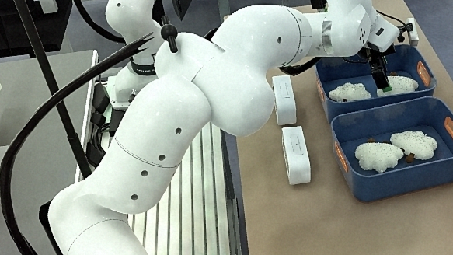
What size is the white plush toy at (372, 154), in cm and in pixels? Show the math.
Real size ≈ 9.8 cm
Edge pixels: (355, 151), (398, 159)
Size in pixels = √((398 − 355)² + (159 − 151)²) = 44 px
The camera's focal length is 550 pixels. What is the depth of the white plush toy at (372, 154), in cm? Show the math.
Distance from the camera = focal length × real size / size in pixels = 550 × 9.8 / 44 = 122.5 cm
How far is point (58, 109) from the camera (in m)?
1.178
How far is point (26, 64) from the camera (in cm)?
184.1
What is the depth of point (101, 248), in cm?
82.8
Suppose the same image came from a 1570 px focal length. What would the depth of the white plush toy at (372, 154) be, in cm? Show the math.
Distance from the camera = focal length × real size / size in pixels = 1570 × 9.8 / 44 = 349.7 cm
